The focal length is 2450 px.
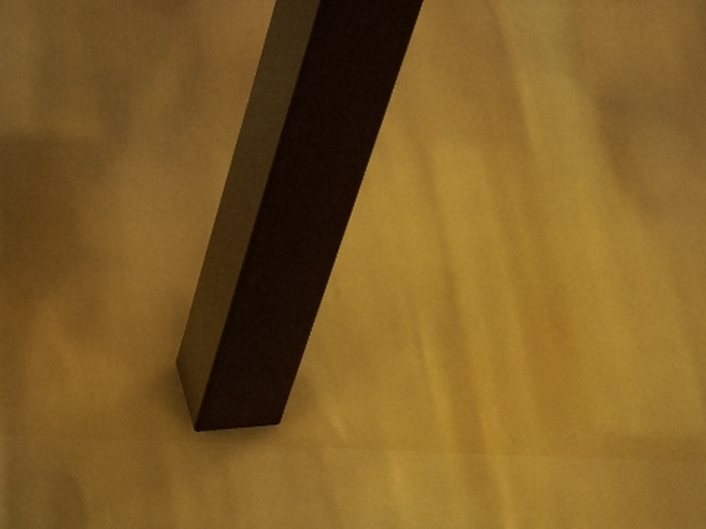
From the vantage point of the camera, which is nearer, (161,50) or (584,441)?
(584,441)

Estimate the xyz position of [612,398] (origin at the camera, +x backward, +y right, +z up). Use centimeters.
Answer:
(-55.7, 5.9, -3.1)

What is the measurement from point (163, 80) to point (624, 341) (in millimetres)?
127

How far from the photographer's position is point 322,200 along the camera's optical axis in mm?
473

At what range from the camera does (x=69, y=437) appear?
0.516 m

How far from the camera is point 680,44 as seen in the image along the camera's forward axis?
0.643 meters

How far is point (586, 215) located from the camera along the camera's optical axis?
1.948 ft

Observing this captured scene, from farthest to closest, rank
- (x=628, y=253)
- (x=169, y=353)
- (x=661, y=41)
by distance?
(x=661, y=41) → (x=628, y=253) → (x=169, y=353)

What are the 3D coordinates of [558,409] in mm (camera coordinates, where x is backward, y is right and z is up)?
(-552, 46, -33)

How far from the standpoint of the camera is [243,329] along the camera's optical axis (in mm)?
499

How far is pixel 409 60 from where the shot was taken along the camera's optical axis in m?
0.615

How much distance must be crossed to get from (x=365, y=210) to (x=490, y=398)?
0.059 meters

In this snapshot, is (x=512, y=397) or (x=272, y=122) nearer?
(x=272, y=122)

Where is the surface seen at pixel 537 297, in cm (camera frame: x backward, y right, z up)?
(-57.2, 4.3, -0.8)

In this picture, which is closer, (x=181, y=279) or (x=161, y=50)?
(x=181, y=279)

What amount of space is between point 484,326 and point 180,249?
0.072 metres

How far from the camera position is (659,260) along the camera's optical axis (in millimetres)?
589

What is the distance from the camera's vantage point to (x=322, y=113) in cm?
45.3

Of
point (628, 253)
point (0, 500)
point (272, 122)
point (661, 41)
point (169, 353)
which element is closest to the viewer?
point (272, 122)

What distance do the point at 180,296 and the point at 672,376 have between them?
0.115 m

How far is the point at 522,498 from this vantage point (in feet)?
1.747

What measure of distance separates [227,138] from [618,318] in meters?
0.102

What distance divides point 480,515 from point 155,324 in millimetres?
83
